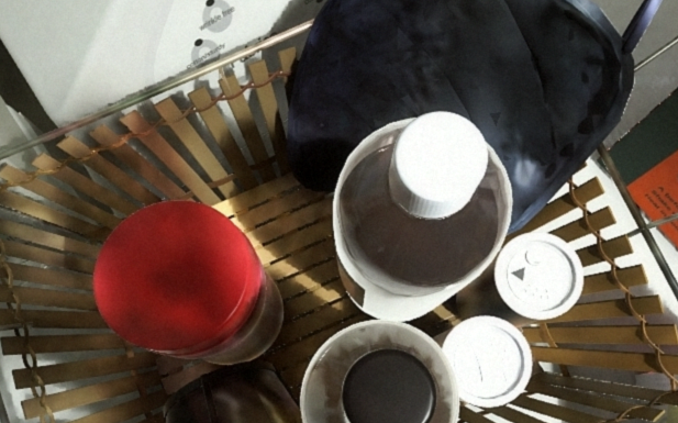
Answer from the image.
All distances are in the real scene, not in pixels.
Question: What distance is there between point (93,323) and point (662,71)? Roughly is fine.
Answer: Estimated: 17 inches.

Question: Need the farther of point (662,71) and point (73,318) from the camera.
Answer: Point (662,71), it's more distant.

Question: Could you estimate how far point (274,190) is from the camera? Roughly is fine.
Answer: It's about 15 inches away.

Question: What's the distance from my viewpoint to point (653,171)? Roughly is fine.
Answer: I'd estimate 14 inches.

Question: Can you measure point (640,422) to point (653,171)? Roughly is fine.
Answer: Roughly 6 inches.

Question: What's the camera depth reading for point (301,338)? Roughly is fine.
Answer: I'd estimate 14 inches.

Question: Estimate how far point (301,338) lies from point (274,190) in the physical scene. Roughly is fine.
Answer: Approximately 4 inches.

